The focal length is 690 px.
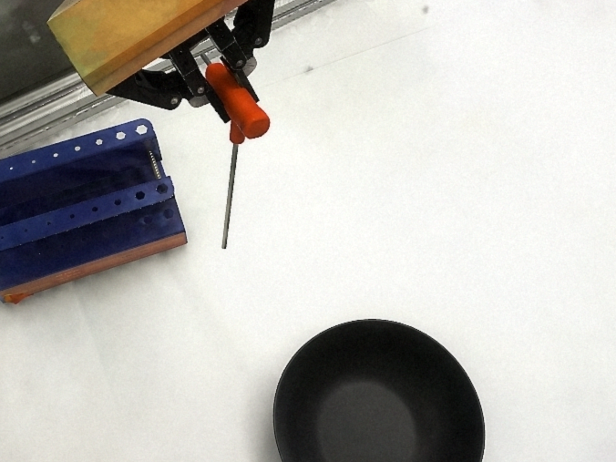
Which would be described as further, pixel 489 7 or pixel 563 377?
pixel 489 7

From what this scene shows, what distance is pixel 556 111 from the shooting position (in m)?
0.796

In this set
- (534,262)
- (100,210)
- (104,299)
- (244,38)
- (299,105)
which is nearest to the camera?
(244,38)

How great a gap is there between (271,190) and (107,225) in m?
0.175

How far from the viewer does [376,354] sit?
25.53 inches

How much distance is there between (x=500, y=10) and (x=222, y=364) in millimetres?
549

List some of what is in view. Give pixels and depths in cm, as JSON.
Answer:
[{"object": "black bowl", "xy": [366, 417], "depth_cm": 64.0}, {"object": "orange hex key", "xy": [253, 126], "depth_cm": 44.8}, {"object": "blue tool holder", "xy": [93, 190], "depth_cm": 71.6}]

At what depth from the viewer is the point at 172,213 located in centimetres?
71.1

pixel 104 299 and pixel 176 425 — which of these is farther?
pixel 104 299

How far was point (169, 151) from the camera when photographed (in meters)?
0.743

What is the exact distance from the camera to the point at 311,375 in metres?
0.635

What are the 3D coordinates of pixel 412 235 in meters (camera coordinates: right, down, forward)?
(0.107, 0.004, 0.721)

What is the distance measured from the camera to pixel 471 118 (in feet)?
2.578

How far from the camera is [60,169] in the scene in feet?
2.111

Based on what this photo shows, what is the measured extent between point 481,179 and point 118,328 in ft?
1.347

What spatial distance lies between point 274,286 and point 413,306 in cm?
13.7

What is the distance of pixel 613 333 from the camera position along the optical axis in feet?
2.275

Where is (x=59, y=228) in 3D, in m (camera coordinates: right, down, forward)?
(-0.226, -0.002, 0.613)
